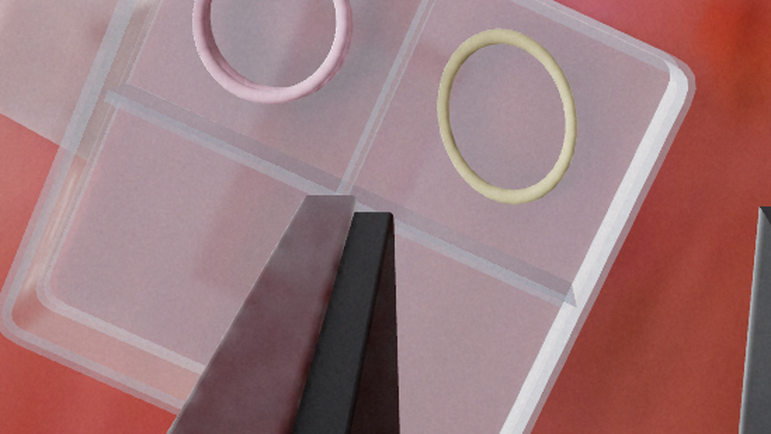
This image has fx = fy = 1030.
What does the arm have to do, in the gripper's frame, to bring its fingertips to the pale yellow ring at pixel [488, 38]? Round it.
Left: 0.01 meters / up: 0.01 meters / forward: 0.05 meters

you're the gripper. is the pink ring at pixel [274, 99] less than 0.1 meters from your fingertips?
Yes

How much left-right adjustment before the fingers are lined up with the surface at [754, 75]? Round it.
Right: 0.03 meters

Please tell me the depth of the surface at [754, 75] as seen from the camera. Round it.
0.14 meters

